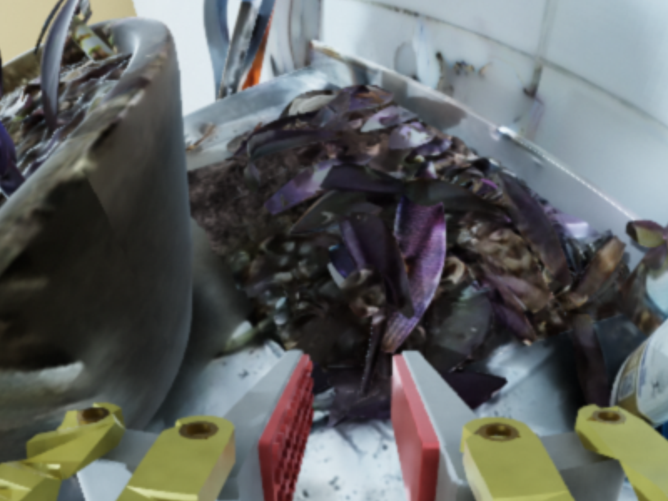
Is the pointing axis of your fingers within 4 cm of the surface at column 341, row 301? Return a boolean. True
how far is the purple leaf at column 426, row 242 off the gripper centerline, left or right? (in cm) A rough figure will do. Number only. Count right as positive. +4
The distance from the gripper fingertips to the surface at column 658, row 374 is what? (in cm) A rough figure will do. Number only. 14
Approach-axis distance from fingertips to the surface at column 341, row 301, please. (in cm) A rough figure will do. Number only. 8
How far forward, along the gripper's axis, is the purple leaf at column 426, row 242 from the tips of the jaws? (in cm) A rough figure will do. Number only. 8
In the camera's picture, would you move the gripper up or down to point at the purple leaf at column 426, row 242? up
